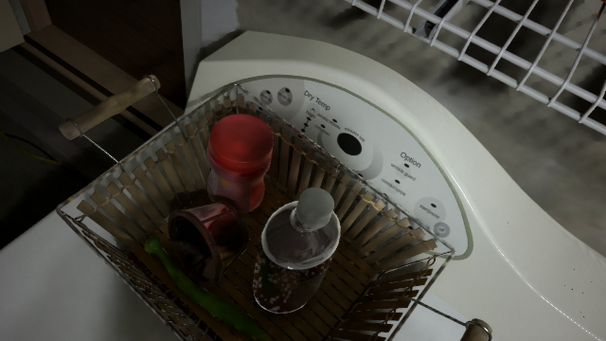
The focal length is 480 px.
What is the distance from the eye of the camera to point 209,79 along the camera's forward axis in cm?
63.0

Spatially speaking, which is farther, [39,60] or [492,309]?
[39,60]

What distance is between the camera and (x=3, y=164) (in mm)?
1611

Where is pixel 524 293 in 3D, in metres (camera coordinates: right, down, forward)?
(0.237, 0.131, 0.513)

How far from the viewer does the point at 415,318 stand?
1.801 feet

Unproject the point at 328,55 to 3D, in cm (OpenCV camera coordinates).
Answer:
(3.0, -13.7, 57.1)

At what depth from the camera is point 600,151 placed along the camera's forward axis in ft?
2.356

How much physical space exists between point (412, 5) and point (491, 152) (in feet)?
1.725

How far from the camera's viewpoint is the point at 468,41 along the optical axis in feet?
1.203

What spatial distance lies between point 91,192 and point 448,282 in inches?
17.24

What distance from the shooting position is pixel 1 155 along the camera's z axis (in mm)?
1629

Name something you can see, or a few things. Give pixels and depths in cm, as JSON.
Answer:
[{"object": "brown basket", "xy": [480, 331], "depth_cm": 39.8}, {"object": "dark container", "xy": [198, 252], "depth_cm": 54.2}, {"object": "bottle", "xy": [290, 254], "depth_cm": 40.3}]

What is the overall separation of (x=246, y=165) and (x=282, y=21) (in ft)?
1.696

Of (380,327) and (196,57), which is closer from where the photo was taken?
(380,327)

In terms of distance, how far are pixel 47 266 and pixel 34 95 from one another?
127.4 centimetres

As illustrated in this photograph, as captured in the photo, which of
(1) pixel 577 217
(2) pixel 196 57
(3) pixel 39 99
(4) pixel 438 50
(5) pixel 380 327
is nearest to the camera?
(5) pixel 380 327

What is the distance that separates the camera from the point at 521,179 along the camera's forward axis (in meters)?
0.835

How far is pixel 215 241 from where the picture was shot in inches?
18.75
